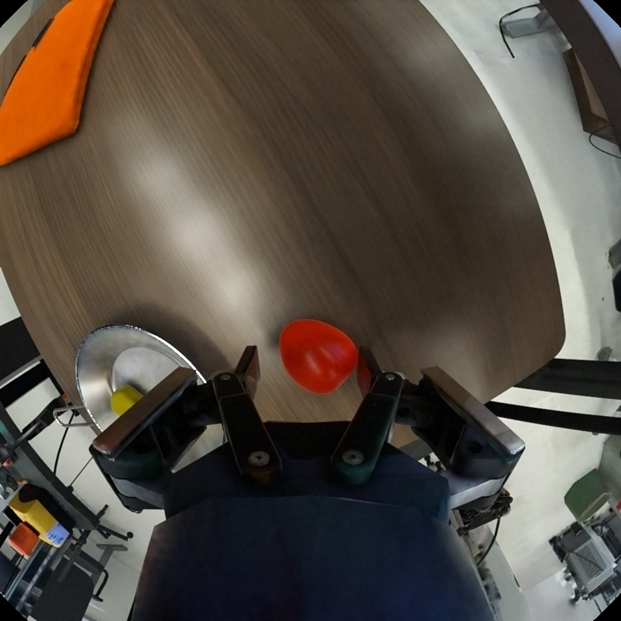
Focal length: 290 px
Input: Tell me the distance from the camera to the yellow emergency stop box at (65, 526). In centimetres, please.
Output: 21.7
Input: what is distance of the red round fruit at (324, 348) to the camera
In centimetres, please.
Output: 15.1
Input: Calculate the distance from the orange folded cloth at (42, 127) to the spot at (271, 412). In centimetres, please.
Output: 30.5
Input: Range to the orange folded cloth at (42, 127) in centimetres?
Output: 12.9
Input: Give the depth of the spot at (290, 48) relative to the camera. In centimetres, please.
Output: 13.1
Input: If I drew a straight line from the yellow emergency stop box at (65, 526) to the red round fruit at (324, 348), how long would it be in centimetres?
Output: 45.5
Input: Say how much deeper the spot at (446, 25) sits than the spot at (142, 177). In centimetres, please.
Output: 43.6
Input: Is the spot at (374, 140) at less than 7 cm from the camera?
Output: No
